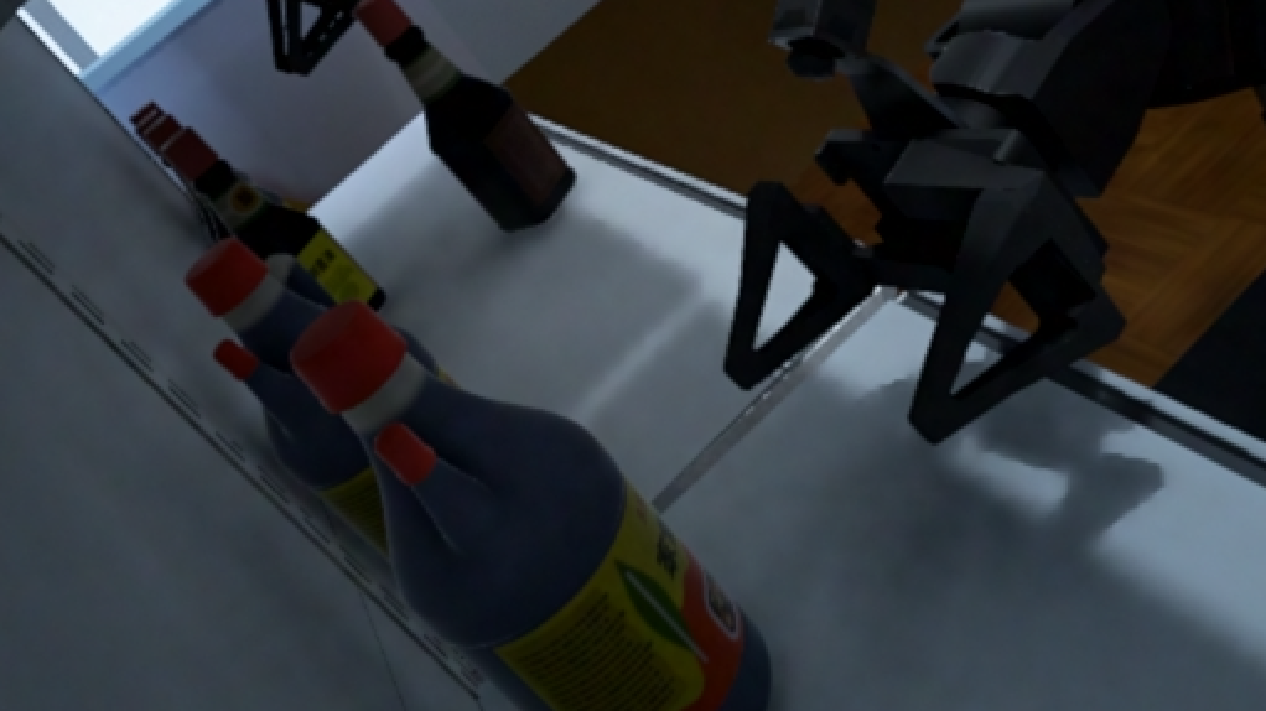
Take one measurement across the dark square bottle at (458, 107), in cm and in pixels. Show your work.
Actual size ≈ 17.5 cm
Endpoints: (397, 37), (552, 215)
Size in the image = √((552 - 397)² + (215 - 37)²) = 236 px
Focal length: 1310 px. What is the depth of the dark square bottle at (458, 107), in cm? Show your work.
Depth = focal length × actual size / size in the image = 1310 × 17.5 / 236 = 97.1 cm
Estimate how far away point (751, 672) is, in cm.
48.5
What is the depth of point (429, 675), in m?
0.557
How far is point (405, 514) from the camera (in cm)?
43.7
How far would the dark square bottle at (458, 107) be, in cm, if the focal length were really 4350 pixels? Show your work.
Depth = focal length × actual size / size in the image = 4350 × 17.5 / 236 = 322.6 cm
